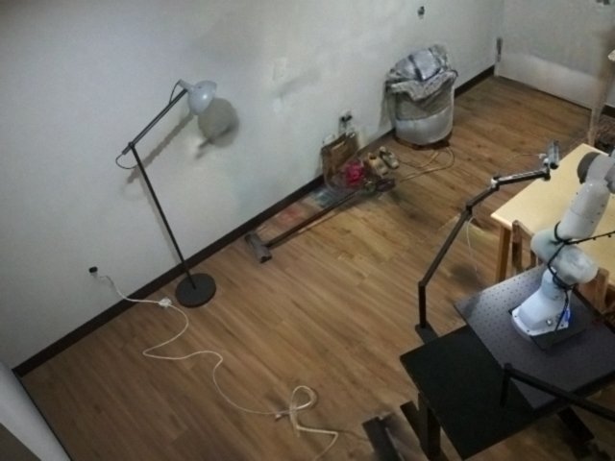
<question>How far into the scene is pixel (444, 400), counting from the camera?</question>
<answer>Approximately 227cm</answer>
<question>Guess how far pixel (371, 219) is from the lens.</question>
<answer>Approximately 410cm</answer>
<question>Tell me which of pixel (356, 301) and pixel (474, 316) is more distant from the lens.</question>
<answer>Pixel (356, 301)</answer>
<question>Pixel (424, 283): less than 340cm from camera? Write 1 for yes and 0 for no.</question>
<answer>1</answer>
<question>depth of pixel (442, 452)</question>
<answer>Approximately 282cm</answer>
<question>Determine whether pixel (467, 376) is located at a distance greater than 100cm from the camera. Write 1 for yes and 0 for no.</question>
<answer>1</answer>
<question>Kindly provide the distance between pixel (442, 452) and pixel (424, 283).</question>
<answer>Approximately 99cm</answer>
